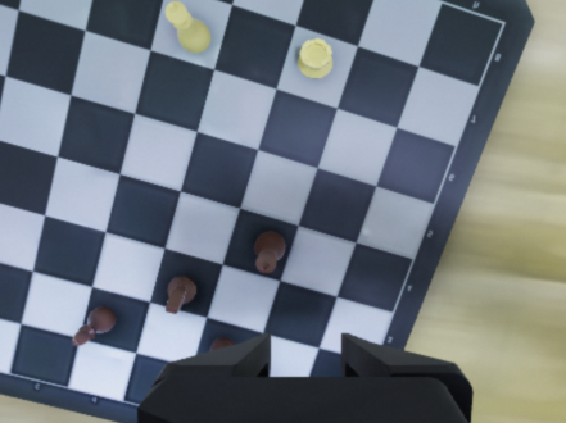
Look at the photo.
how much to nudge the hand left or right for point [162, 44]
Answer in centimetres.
8.0 cm to the left.
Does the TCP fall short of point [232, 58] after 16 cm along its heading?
No.
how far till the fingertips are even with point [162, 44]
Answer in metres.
0.066 m.
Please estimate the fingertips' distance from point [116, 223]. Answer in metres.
0.138 m.
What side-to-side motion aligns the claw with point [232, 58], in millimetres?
41 mm to the left.
